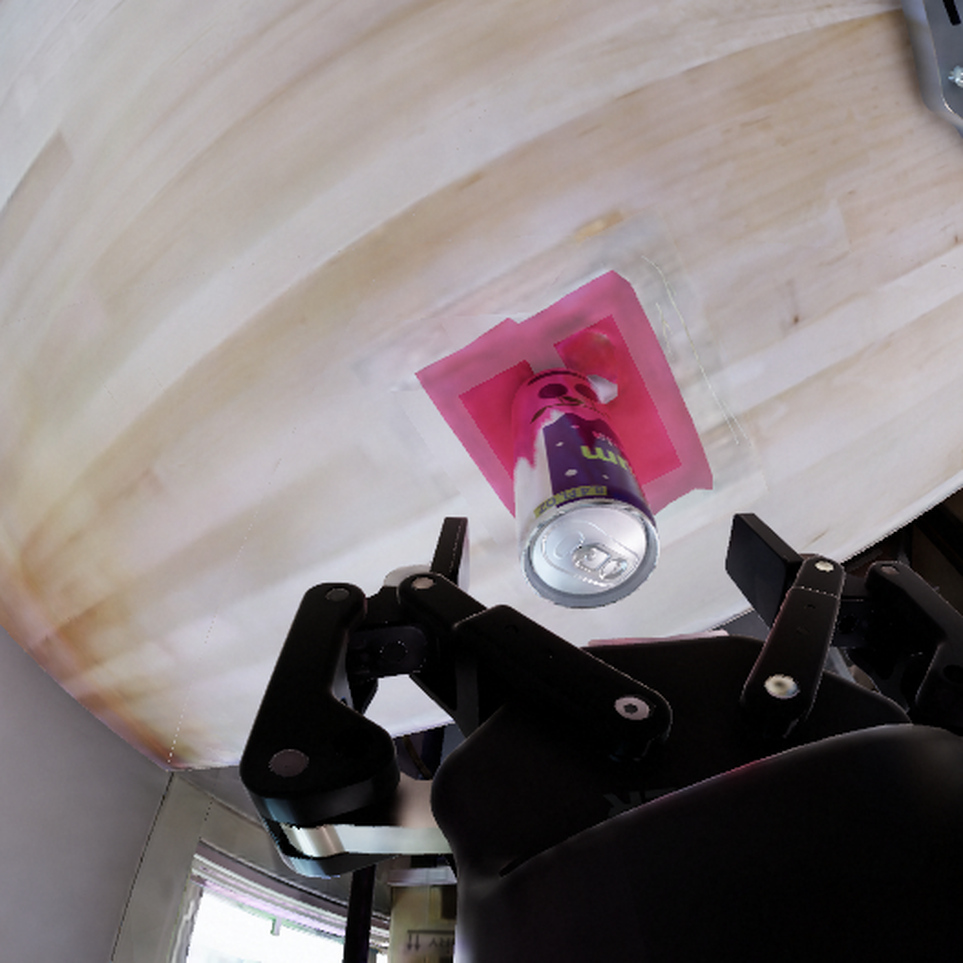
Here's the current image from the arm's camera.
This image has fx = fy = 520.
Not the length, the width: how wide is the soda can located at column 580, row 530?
4.9 cm
